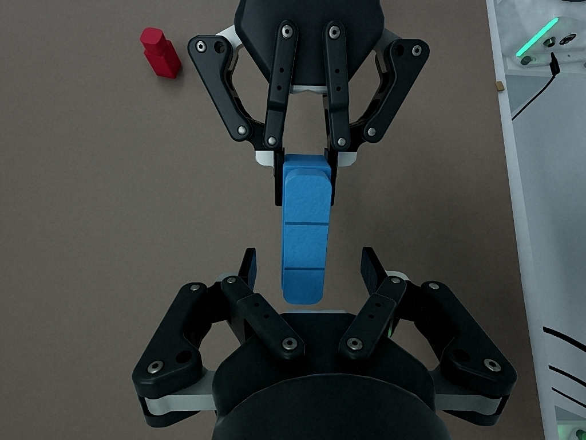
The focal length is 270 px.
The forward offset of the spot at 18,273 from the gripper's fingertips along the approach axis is 9.7 cm.
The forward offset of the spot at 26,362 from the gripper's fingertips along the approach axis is 3.7 cm.
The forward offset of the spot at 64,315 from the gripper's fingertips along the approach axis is 6.8 cm.
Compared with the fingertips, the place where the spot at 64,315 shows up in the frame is lower.
